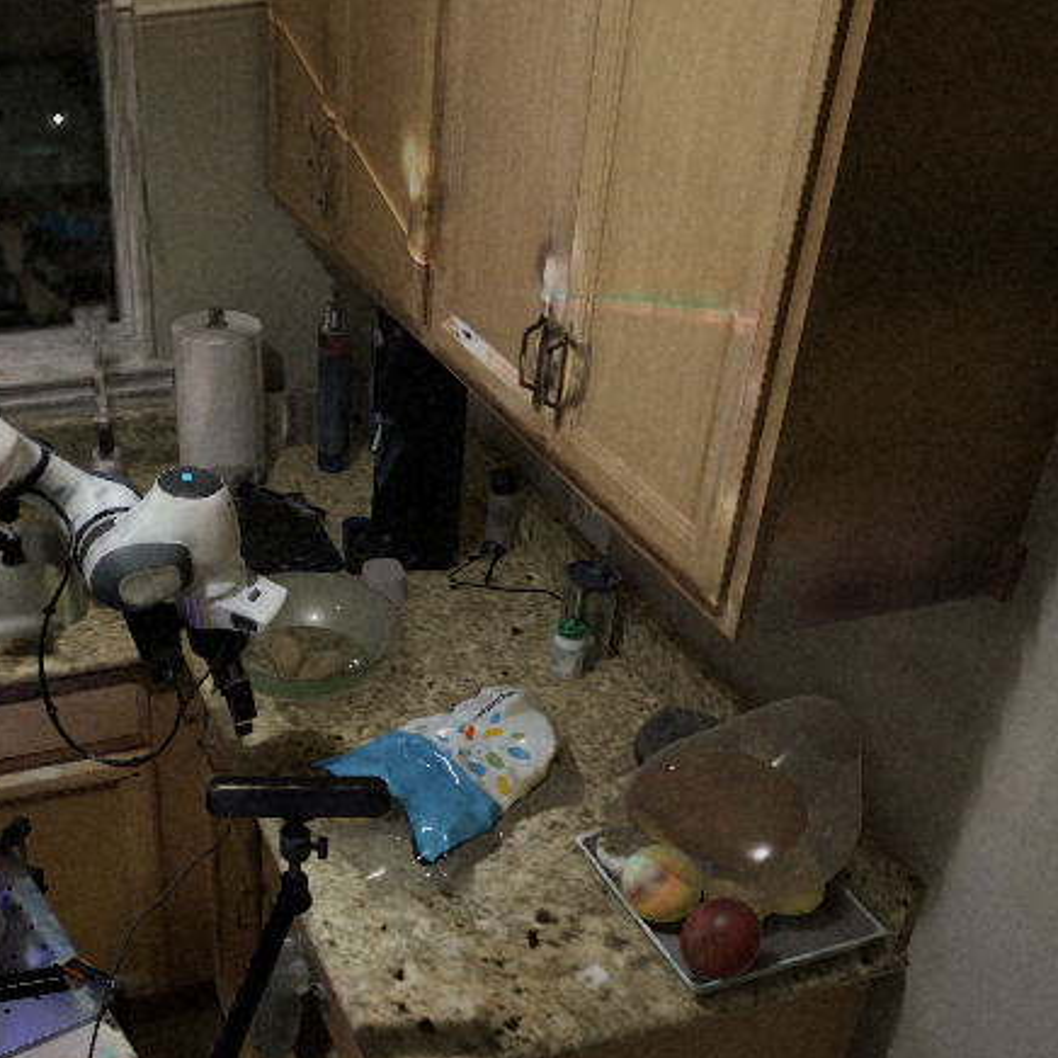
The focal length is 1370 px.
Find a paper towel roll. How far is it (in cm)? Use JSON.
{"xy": [209, 394], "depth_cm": 242.2}
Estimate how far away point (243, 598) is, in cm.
154.3
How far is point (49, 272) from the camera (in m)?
2.474
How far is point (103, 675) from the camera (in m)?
2.165
